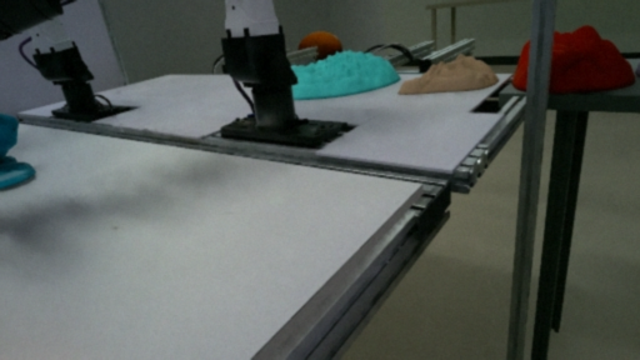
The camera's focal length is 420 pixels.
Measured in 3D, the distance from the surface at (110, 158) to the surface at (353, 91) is four hundred sixty-seven millimetres.
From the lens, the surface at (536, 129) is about seven hundred eighteen millimetres away.
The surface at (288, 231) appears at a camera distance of three hundred ninety millimetres.
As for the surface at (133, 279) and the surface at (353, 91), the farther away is the surface at (353, 91).
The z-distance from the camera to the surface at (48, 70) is nine hundred twenty-nine millimetres.
